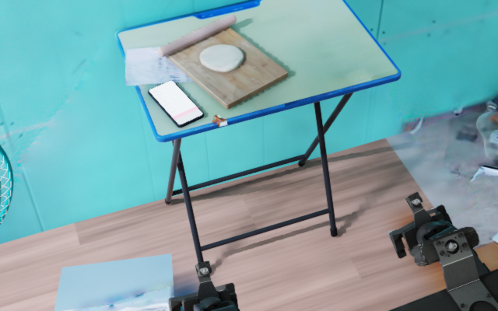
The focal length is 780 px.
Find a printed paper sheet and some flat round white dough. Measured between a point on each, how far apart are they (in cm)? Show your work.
Printed paper sheet: at (147, 61), depth ≈ 205.4 cm
Flat round white dough: at (209, 55), depth ≈ 202.5 cm
Offset in the image plane ≈ 16.7 cm
Depth offset = 205.4 − 202.5 = 2.9 cm
Total distance = √(offset in the image plane² + depth offset²) = √(16.7² + 2.9²) = 16.9 cm
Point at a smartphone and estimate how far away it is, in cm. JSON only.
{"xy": [179, 113], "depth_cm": 190.1}
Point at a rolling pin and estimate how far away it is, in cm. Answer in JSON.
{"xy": [228, 22], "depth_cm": 210.9}
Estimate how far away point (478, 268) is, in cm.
157.3
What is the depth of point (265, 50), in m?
2.08
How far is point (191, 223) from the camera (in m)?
2.40
